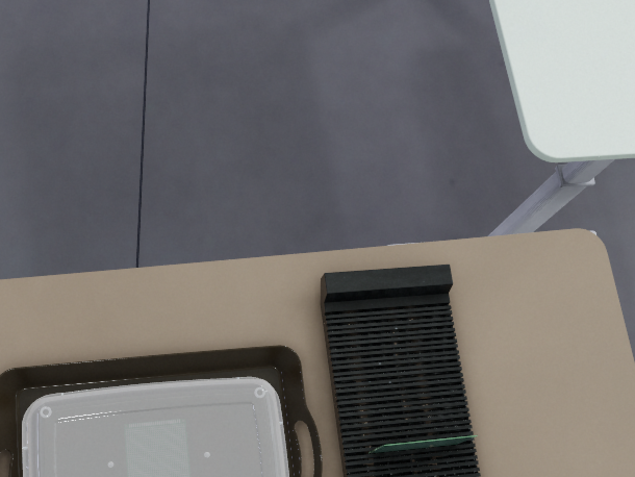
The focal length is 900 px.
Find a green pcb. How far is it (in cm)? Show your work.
Position in the image: (380, 449)
Edges: (374, 449), (470, 439)
Apparent size = √((470 - 374)² + (449 - 439)²) = 97 px
Real size ≈ 12.6 cm
Distance from the camera = focal length × real size / apparent size = 900 × 12.6 / 97 = 116.9 cm
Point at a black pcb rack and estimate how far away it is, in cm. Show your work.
Position in the image: (381, 289)
Edges: (339, 442), (469, 424)
Apparent size = √((469 - 339)² + (442 - 424)²) = 131 px
Real size ≈ 17.7 cm
Distance from the camera = focal length × real size / apparent size = 900 × 17.7 / 131 = 121.6 cm
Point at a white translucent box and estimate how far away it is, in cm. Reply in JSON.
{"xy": [132, 442], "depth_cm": 104.7}
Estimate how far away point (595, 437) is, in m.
1.235
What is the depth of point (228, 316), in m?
1.217
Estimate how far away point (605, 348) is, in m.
1.275
